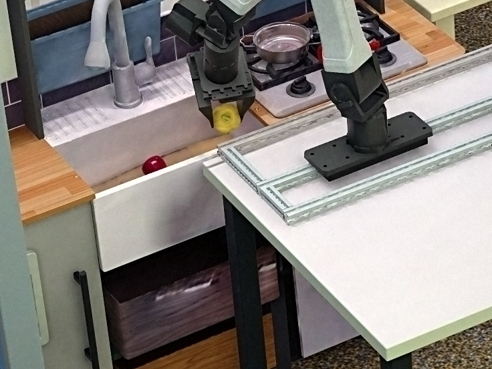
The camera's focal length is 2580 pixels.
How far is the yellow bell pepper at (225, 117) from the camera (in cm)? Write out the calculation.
Actual size ≈ 4.5 cm
Edges: (221, 105), (230, 130)
Size in pixels = √((230 − 221)² + (130 − 105)²) = 27 px
Depth = focal length × actual size ÷ size in pixels = 2580 × 4.5 ÷ 27 = 430.0 cm
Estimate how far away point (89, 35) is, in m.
4.268
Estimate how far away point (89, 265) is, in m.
4.201
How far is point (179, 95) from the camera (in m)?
4.336
